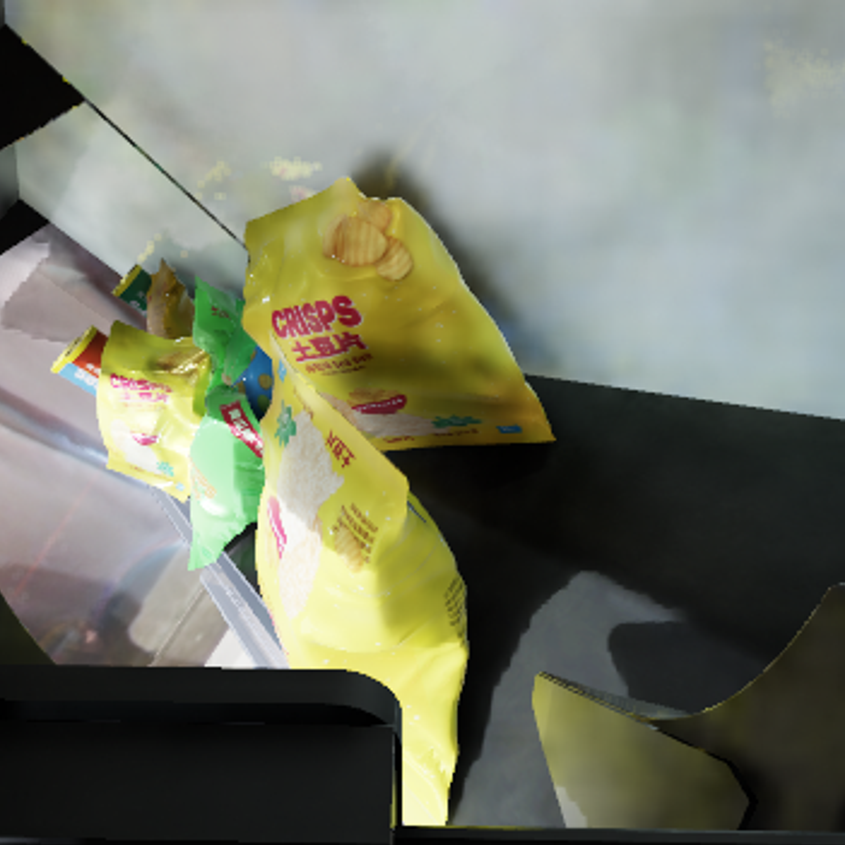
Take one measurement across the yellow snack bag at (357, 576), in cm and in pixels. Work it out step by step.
True size ≈ 26.2 cm
Edges: (272, 362), (447, 802)
Size in pixels = √((447 - 272)² + (802 - 362)²) = 474 px
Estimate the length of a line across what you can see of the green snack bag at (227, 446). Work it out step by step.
True size ≈ 16.9 cm
Edges: (227, 385), (227, 541)
Size in pixels = 541 - 385 = 156 px
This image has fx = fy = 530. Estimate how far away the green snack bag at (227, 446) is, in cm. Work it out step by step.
Depth = focal length · true size / size in pixels = 530 · 16.9 / 156 = 57.4 cm
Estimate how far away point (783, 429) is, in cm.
27.7
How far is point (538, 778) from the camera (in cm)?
26.2
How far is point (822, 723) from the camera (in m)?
0.052
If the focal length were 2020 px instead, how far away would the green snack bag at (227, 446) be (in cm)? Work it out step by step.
Depth = focal length · true size / size in pixels = 2020 · 16.9 / 156 = 218.8 cm
